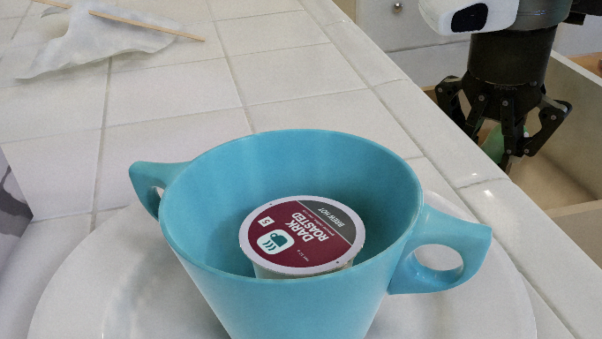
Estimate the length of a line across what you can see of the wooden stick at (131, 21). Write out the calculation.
Real span ≈ 11.6 cm
Edges: (88, 11), (205, 39)
Span in pixels = √((205 - 88)² + (39 - 11)²) = 120 px
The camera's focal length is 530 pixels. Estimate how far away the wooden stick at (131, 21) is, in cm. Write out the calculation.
Distance from the camera = focal length × real span / span in pixels = 530 × 11.6 / 120 = 51.2 cm
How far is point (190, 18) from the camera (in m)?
0.599
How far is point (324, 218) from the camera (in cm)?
21.0
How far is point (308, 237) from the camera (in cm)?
20.1
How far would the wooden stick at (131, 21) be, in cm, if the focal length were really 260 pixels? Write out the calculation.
Distance from the camera = focal length × real span / span in pixels = 260 × 11.6 / 120 = 25.1 cm
